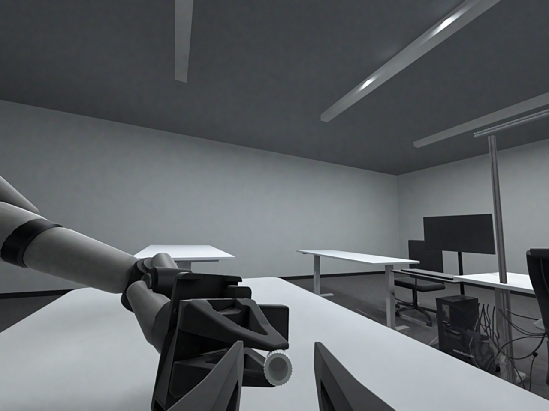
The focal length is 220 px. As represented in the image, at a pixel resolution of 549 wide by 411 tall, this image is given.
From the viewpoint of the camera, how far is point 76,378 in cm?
32.3

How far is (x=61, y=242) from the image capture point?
0.286 meters

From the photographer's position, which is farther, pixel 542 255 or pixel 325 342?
pixel 542 255

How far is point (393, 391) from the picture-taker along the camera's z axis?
0.315 m

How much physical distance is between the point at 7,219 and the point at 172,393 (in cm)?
31.6

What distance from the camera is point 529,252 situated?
36.87 inches

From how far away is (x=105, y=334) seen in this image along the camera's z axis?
0.460m

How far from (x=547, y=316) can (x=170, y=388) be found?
1.537 m

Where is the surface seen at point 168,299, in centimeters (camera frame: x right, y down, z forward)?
(-11.7, 10.3, 24.3)

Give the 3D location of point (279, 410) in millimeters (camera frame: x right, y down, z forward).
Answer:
(7, 256, 276)

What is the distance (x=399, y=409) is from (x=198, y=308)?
1.018ft

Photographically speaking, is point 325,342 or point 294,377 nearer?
point 294,377

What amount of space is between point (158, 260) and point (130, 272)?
0.141 feet

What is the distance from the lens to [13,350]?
389 millimetres

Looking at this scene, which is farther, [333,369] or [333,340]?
[333,340]

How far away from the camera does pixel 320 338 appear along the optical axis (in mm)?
470

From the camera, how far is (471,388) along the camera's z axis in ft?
1.073
